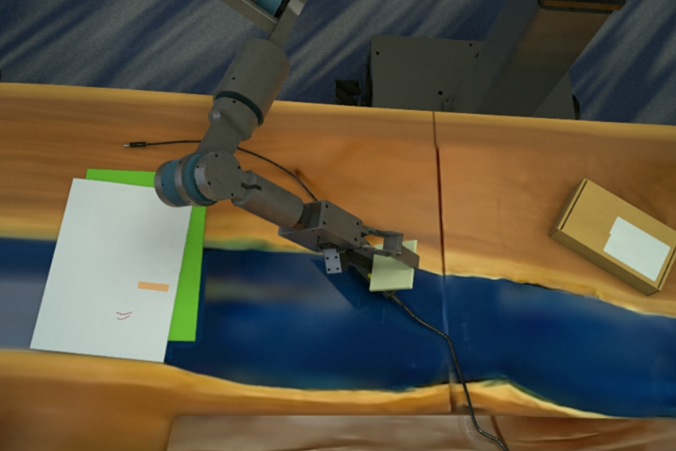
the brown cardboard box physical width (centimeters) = 13.0
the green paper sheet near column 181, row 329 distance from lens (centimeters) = 102.9
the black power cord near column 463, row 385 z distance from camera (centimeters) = 103.0
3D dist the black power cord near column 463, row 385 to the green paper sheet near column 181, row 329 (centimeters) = 47.3
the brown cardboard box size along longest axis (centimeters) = 21.5
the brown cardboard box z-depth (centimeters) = 111.2
